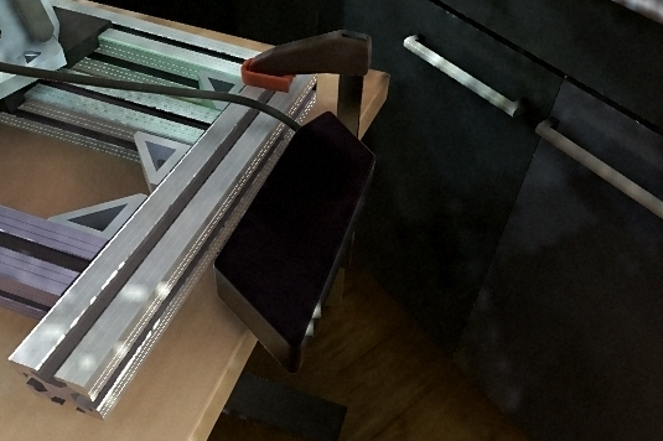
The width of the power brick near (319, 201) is 63 millimetres.
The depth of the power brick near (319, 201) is 314 millimetres.
